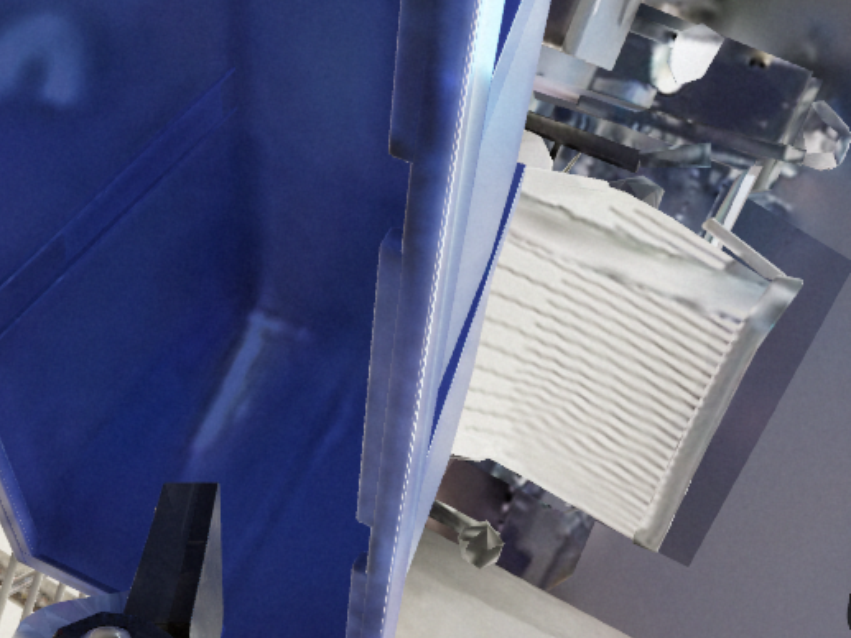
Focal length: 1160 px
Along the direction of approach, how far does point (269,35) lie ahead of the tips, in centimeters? approx. 21.2 cm
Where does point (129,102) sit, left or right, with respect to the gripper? left
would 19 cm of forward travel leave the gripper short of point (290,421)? yes
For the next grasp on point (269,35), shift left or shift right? left
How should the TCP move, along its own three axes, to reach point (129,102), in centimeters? left: 8.4 cm, up: 4.0 cm, forward: 18.3 cm
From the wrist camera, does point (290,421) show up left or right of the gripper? left
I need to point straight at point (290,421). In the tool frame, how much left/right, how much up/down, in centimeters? left: 4.1 cm, down: 8.0 cm
